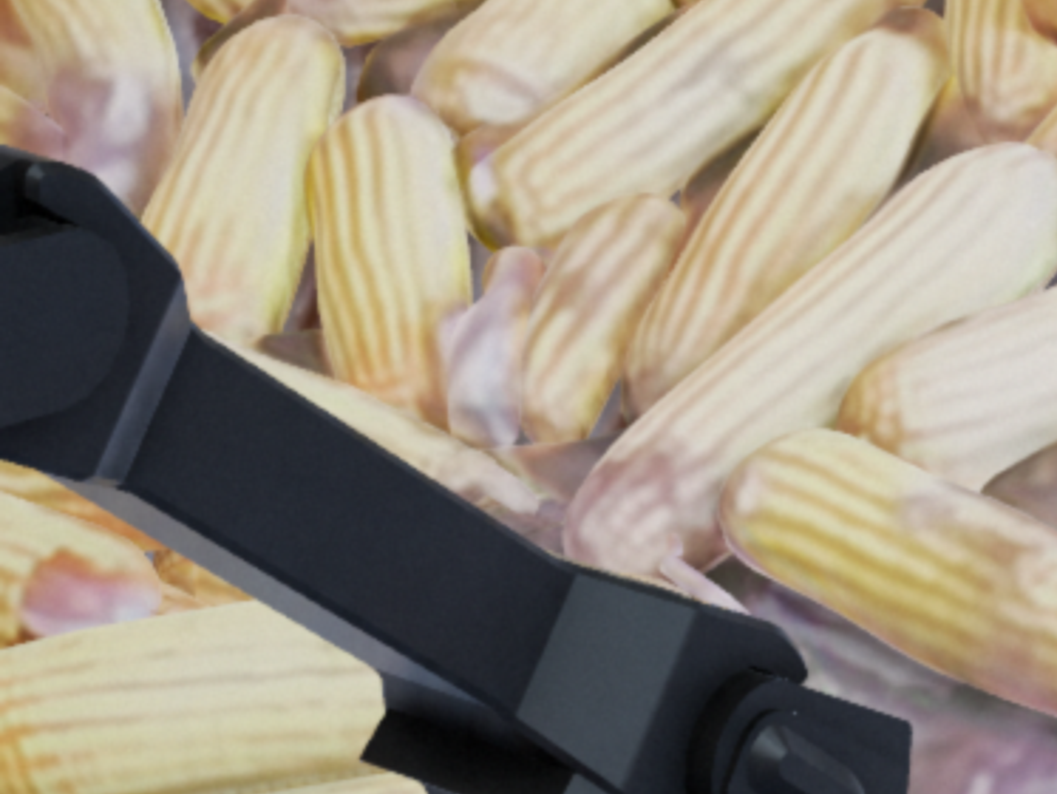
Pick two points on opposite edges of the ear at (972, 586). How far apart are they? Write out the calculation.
Physical span ≈ 5.1 cm
Edge pixels: (931, 669), (1012, 507)
Span in the image = √((1012 − 931)² + (669 − 507)²) = 181 px
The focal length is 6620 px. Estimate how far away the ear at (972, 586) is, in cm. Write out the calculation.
Depth = focal length × physical span ÷ span in the image = 6620 × 5.1 ÷ 181 = 186.5 cm
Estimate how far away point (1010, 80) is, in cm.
210.1
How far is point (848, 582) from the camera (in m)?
1.892
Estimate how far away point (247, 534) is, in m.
1.324
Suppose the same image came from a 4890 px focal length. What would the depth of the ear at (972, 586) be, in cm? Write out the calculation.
Depth = focal length × physical span ÷ span in the image = 4890 × 5.1 ÷ 181 = 137.8 cm
